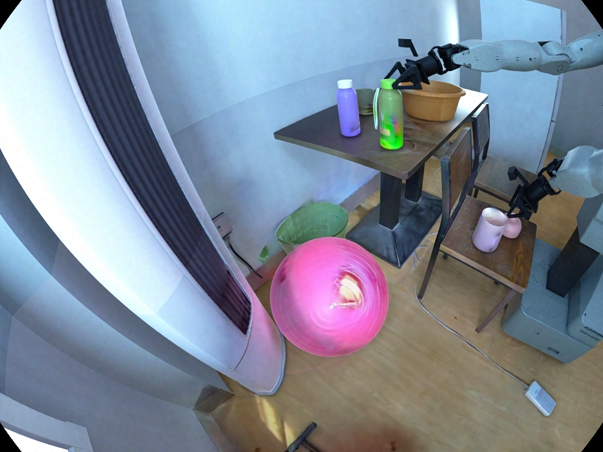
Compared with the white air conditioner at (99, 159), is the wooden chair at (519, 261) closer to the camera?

No

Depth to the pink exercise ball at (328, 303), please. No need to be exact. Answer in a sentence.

The pink exercise ball at (328, 303) has a depth from the camera of 75 centimetres.

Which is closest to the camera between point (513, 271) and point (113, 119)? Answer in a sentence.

Checking point (513, 271) against point (113, 119), the one with less depth is point (113, 119).

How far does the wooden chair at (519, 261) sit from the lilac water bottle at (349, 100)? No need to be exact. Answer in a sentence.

The actual distance between the lilac water bottle at (349, 100) and the wooden chair at (519, 261) is close to 83 centimetres.

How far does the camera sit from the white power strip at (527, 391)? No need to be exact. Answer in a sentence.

The white power strip at (527, 391) is at a depth of 57 centimetres.

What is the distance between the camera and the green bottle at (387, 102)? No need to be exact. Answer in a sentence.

From the lens, the green bottle at (387, 102) is about 59 centimetres away.

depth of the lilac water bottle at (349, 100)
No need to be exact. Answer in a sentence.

The estimated depth of the lilac water bottle at (349, 100) from the camera is 70 centimetres.

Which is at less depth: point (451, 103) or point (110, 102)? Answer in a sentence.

Between point (110, 102) and point (451, 103), the nearer to the camera turns out to be point (110, 102).

